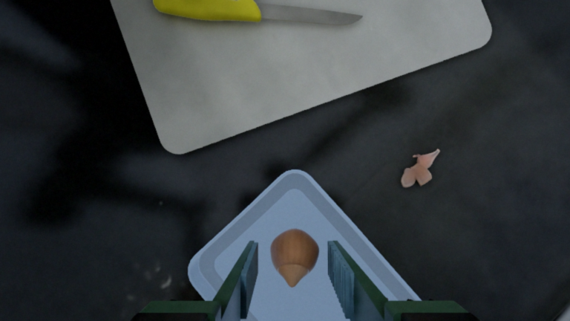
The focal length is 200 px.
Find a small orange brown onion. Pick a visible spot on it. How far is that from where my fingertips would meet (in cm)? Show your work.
Where the fingertips would meet: at (293, 257), depth ≈ 15.0 cm
Small orange brown onion: at (297, 258), depth ≈ 13.8 cm
Forward = object depth − fingertip depth = 13.8 − 15.0 = -1.2 cm
Right of the fingertips ≈ 0.2 cm
Down from the fingertips ≈ -0.5 cm
Straight-line distance = √(forward² + right² + down²) = √((-1.2)² + 0.2² + (-0.5)²) = 1.3 cm
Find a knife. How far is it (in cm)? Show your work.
Position in the image: (257, 10)
Edges: (155, 7), (359, 15)
Span in the image = √((359 − 155)² + (15 − 7)²) = 204 px
True span ≈ 17.6 cm
Distance from the camera = focal length × true span ÷ span in the image = 200 × 17.6 ÷ 204 = 17.3 cm
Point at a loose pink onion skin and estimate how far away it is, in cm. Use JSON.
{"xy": [409, 176], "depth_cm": 17.9}
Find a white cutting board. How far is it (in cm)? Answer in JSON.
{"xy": [200, 107], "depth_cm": 18.0}
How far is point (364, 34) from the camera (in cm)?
18.2
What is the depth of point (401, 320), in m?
0.066
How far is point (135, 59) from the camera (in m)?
0.180
